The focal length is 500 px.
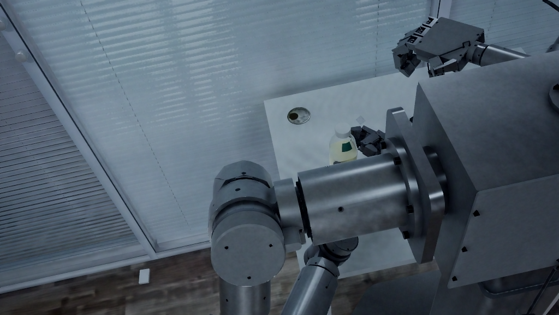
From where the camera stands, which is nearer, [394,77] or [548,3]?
[548,3]

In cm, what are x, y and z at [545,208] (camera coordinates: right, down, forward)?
(29.1, 5.6, 54.8)

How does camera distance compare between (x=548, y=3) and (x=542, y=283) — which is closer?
(x=548, y=3)

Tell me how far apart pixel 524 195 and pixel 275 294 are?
152.4cm

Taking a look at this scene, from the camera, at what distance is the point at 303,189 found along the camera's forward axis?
23.15 inches

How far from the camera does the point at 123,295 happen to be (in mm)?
2012

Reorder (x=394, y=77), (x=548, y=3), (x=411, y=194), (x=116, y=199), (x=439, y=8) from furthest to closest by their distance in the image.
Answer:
(x=116, y=199) → (x=394, y=77) → (x=439, y=8) → (x=411, y=194) → (x=548, y=3)

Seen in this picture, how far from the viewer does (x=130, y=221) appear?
1865mm

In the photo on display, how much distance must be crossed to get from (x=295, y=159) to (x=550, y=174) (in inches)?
34.97

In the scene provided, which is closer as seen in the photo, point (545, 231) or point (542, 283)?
point (545, 231)

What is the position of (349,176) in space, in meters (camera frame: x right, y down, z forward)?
(0.083, 0.022, 0.592)

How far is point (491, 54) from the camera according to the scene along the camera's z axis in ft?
3.097

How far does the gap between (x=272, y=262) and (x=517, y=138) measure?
299 millimetres

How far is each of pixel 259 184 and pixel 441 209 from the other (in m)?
0.219

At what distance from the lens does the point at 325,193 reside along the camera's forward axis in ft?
1.914

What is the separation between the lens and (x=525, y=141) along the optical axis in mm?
534

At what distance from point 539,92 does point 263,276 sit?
14.98 inches

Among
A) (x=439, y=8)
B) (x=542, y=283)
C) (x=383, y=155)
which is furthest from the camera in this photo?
(x=439, y=8)

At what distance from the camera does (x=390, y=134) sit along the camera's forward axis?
63.9 centimetres

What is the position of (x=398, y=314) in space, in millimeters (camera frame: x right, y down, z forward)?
(339, 446, 1422)

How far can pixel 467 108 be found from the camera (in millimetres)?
573

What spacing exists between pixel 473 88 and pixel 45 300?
198.5 centimetres

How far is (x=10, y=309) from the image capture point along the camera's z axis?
2.032 metres
